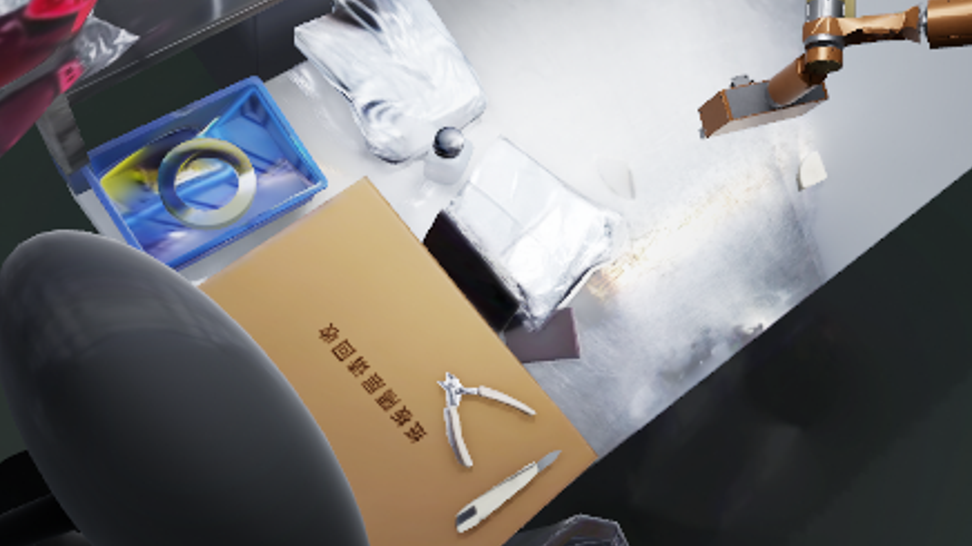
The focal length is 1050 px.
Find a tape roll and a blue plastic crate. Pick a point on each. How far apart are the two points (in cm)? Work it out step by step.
Tape roll: at (172, 161), depth ≈ 135.1 cm
Blue plastic crate: at (226, 114), depth ≈ 139.1 cm
Difference in the image plane ≈ 8.7 cm
Depth difference = 139.1 - 135.1 = 4.0 cm
Total distance = √(difference in the image plane² + depth difference²) = √(8.7² + 4.0²) = 9.6 cm
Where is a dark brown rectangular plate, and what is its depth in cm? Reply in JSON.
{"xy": [562, 342], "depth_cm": 148.1}
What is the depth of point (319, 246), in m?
1.36
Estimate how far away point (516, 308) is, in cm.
144.7
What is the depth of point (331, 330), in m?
1.34
